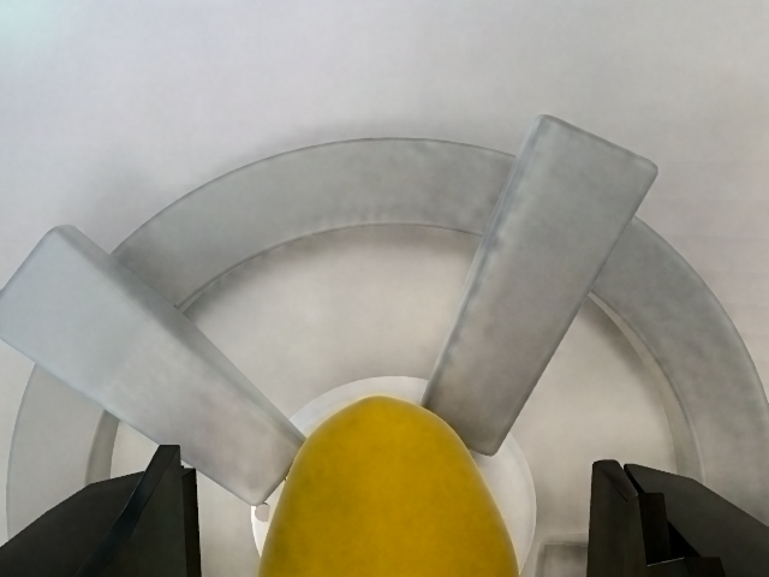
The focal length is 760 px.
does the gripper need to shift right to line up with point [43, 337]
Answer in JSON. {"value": false}
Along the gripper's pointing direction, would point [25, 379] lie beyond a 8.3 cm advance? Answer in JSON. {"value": false}
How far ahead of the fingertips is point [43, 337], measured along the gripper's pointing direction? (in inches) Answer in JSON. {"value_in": 0.4}
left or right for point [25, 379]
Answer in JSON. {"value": "left"}
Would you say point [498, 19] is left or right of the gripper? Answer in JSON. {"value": "right"}
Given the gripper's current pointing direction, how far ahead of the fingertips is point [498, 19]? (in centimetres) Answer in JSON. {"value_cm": 3.5}
